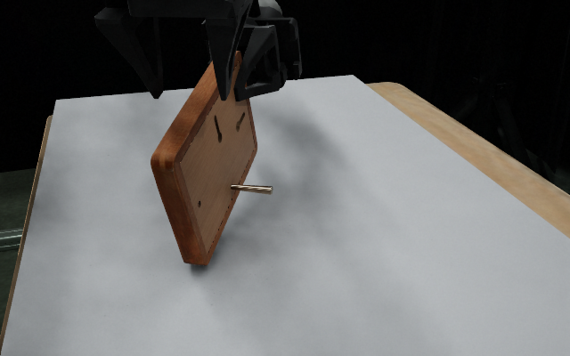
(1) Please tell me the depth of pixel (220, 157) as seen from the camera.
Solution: 19.8 inches
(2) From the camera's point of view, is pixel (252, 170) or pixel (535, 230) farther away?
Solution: pixel (252, 170)
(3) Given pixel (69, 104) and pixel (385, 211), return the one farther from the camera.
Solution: pixel (69, 104)
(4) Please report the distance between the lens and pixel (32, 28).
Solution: 60.5 inches
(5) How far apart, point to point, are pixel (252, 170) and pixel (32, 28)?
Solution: 45.4 inches
